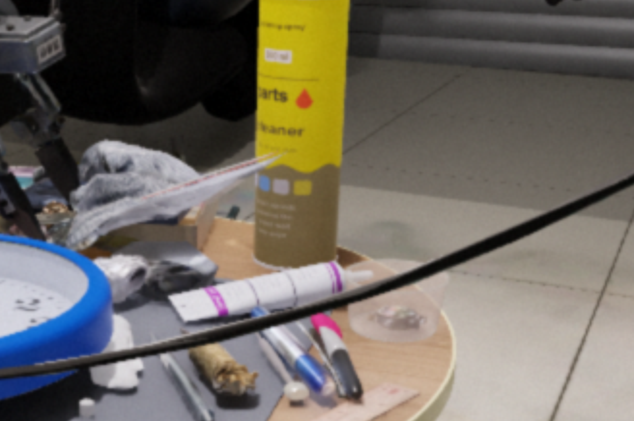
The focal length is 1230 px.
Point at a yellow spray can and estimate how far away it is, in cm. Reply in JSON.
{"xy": [281, 224], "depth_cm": 91.8}
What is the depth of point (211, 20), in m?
2.28
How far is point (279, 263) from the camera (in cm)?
92.9
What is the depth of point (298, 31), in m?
0.86
